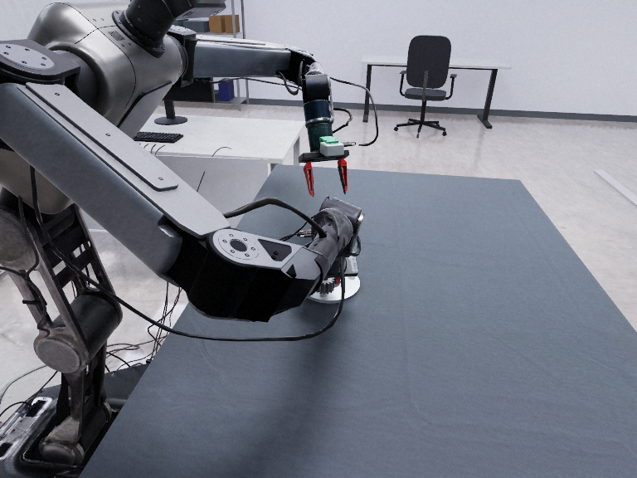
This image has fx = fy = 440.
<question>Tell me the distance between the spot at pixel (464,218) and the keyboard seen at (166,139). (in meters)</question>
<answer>That's roughly 1.691m.</answer>
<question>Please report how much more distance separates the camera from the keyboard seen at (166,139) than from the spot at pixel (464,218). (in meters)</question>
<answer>That's about 1.056m.</answer>
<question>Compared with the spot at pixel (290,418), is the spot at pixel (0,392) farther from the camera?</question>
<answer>yep</answer>
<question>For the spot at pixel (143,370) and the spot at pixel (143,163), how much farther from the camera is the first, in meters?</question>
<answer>Roughly 1.029m.</answer>
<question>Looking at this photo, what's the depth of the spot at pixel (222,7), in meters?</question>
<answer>It's roughly 0.751m from the lens.</answer>
